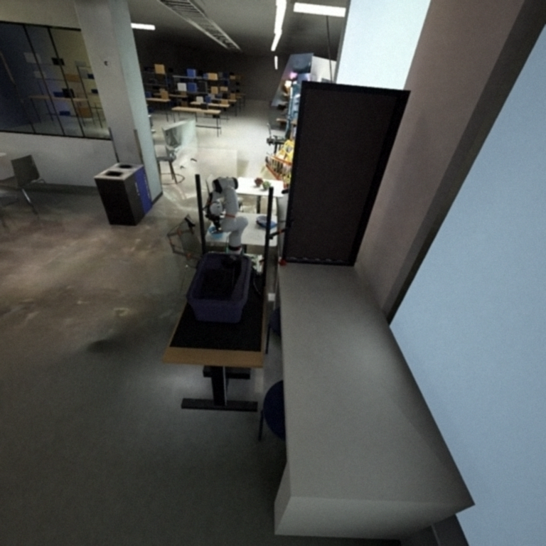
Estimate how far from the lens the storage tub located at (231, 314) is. about 175 cm
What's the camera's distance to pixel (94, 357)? about 233 cm
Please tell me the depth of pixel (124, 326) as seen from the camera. about 263 cm
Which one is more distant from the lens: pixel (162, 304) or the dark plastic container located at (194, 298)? pixel (162, 304)
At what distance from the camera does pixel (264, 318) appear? about 188 cm
